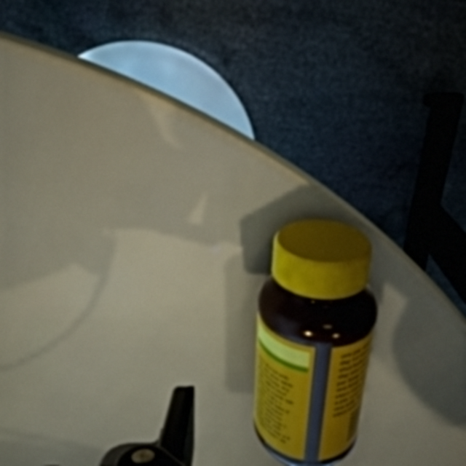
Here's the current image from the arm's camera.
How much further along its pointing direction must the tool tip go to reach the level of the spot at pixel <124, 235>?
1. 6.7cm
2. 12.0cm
1
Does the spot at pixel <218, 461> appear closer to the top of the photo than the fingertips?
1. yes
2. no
2
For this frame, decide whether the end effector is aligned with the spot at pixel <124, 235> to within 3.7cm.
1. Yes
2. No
2
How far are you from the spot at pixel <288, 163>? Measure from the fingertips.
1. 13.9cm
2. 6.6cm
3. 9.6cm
3
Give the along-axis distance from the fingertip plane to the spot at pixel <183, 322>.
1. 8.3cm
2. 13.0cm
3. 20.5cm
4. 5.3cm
1
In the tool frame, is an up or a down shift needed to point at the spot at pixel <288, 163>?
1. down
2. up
2
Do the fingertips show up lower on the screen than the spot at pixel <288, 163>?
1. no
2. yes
2
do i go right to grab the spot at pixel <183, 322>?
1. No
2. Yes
1
